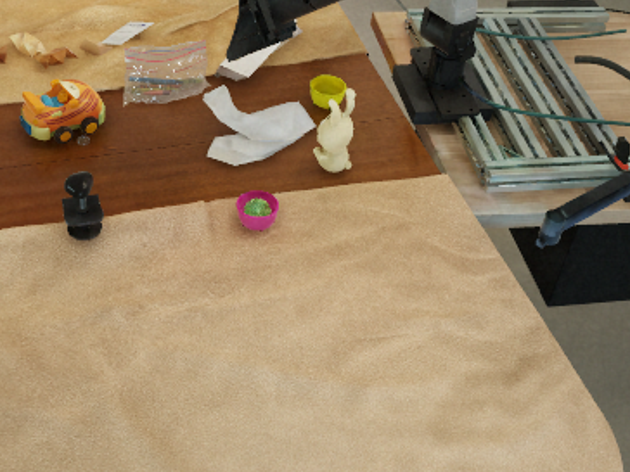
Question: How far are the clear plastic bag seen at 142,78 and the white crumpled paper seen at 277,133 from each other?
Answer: approx 24 cm

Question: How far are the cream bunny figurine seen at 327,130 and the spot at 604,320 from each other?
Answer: approx 120 cm

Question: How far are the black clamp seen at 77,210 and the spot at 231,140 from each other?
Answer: approx 33 cm

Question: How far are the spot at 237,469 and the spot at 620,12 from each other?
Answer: approx 138 cm

